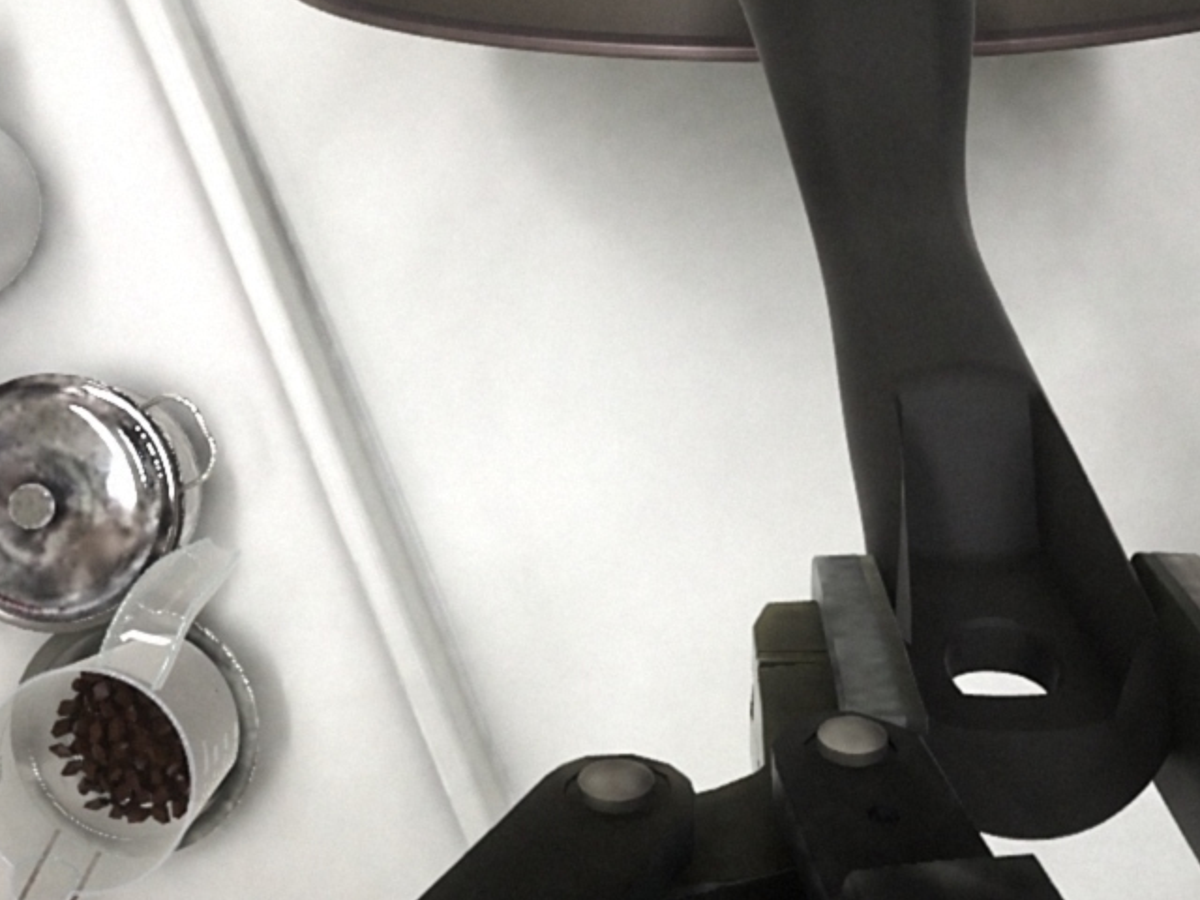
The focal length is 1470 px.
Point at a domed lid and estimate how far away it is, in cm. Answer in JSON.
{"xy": [12, 527], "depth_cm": 56.0}
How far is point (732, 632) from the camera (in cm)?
59.6
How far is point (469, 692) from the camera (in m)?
0.600
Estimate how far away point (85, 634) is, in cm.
58.8
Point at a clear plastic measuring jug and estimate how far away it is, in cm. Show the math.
Location: (59, 829)
Edge pixels: (71, 664), (200, 809)
Size in pixels = √((200 − 71)² + (809 − 664)²) = 194 px
Physical size ≈ 7.0 cm
Depth = focal length × physical size / size in pixels = 1470 × 7.0 / 194 = 53.0 cm
